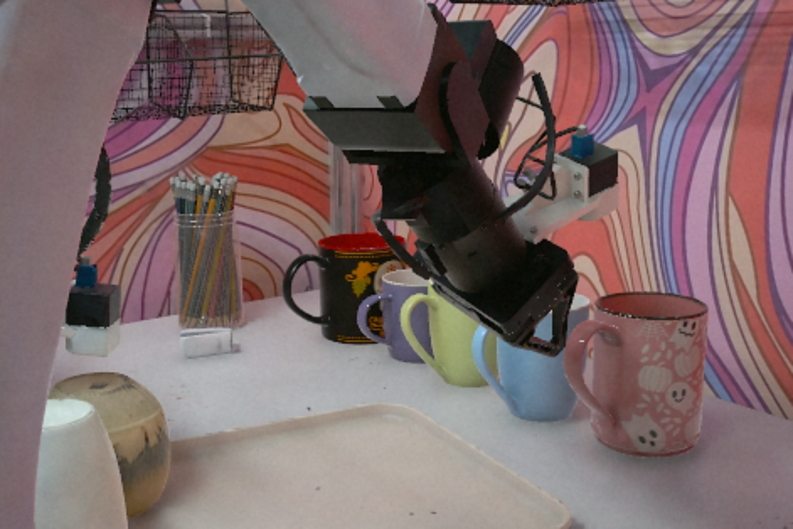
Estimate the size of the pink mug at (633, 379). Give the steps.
Real size ≈ 14.1 cm
Endpoints: (628, 454), (639, 291)
Size in pixels = sqrt((639 - 628)^2 + (454 - 291)^2) = 163 px
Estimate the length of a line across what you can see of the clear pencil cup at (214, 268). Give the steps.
Real size ≈ 7.9 cm
Endpoints: (175, 271), (240, 267)
Size in pixels = sqrt((240 - 175)^2 + (271 - 267)^2) = 65 px
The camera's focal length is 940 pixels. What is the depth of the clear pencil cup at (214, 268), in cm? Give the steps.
Depth = focal length * real size / size in pixels = 940 * 7.9 / 65 = 114.2 cm
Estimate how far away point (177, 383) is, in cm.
96.0
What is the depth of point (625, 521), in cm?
65.0
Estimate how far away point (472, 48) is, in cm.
56.4
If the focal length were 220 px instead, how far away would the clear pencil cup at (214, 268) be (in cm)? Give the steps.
Depth = focal length * real size / size in pixels = 220 * 7.9 / 65 = 26.7 cm
